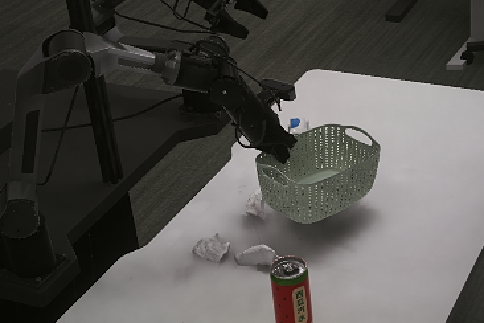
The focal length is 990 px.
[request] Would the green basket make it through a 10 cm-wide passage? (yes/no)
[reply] No.
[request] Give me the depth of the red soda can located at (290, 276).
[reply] Roughly 146 cm from the viewpoint.
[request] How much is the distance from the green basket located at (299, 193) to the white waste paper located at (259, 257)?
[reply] Approximately 13 cm.
